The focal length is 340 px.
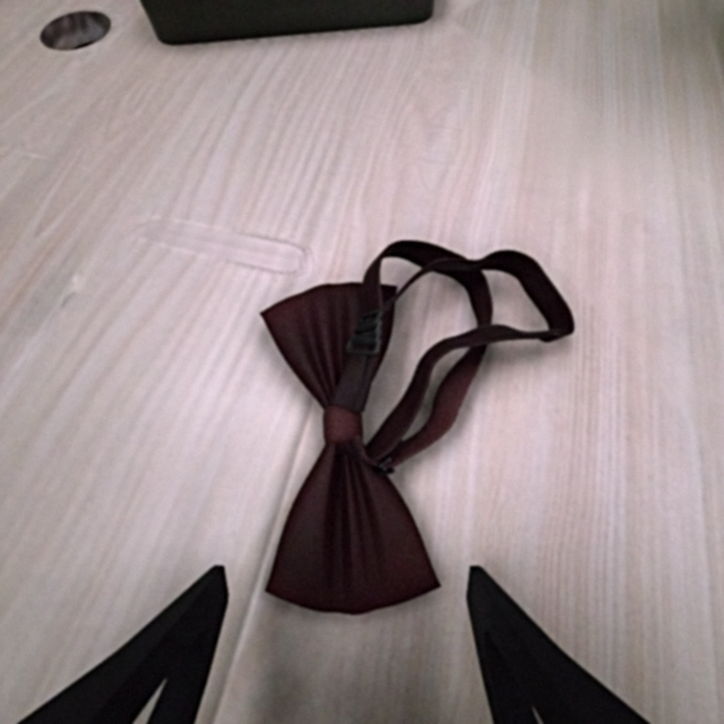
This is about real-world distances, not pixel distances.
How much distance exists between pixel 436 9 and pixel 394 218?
0.656 ft

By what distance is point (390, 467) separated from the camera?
119mm

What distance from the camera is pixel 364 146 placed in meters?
0.198

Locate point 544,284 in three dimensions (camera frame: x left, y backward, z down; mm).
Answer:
(-78, -144, -33)

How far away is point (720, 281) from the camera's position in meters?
0.161

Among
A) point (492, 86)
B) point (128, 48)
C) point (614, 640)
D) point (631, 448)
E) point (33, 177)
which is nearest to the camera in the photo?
point (614, 640)

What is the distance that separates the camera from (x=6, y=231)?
0.178 meters

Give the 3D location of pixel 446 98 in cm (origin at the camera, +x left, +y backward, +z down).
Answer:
(-5.3, -21.2, -16.5)

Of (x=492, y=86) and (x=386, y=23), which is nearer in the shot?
(x=492, y=86)

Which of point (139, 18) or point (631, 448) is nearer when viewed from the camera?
point (631, 448)

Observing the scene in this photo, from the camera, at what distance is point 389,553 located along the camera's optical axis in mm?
112

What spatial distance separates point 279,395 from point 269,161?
0.140 m

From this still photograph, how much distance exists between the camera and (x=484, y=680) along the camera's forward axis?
0.288ft

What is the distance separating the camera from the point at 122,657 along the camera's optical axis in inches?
2.56

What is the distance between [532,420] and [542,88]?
21.6 cm

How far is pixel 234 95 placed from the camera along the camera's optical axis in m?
0.216

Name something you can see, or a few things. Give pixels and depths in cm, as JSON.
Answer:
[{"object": "dark red bow tie", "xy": [334, 345], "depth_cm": 13.5}]

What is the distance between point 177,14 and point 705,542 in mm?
394
